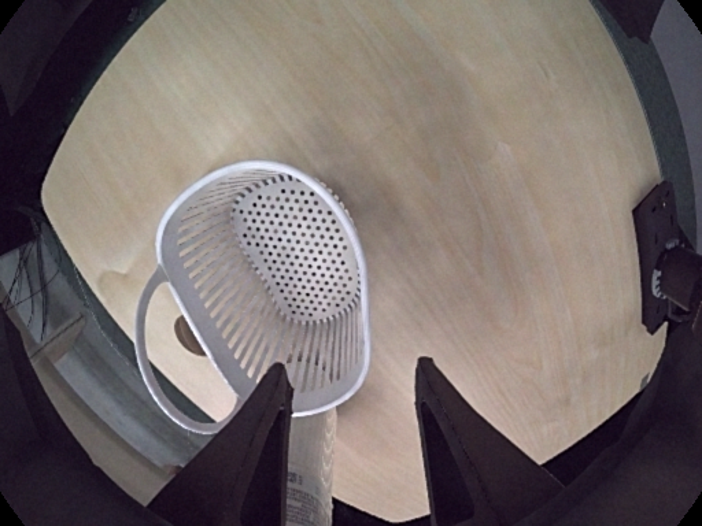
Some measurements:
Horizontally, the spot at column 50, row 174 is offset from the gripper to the left.
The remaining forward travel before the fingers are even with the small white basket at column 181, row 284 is 0.05 metres.
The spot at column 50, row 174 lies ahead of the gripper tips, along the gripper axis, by 0.16 metres.
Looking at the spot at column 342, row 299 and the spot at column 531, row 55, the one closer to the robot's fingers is the spot at column 342, row 299.
